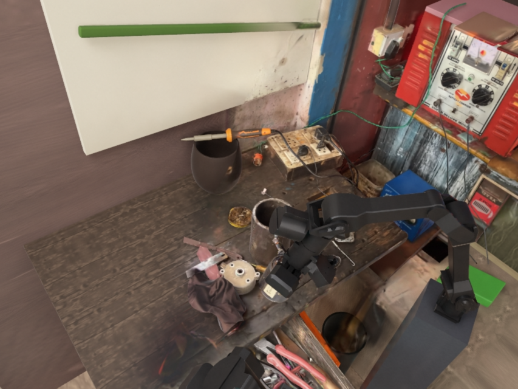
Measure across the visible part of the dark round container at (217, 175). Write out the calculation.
Real size ≈ 15.0 cm
Opposite edges: (191, 165), (242, 165)
Size in the image = 242 − 191 = 51 px
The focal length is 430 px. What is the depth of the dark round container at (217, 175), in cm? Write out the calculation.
Depth = focal length × real size ÷ size in the image = 430 × 15.0 ÷ 51 = 126.5 cm
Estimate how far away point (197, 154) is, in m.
1.23
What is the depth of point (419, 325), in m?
1.13
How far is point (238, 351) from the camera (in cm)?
64.9
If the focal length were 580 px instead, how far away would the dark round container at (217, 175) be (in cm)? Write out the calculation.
Depth = focal length × real size ÷ size in the image = 580 × 15.0 ÷ 51 = 170.6 cm
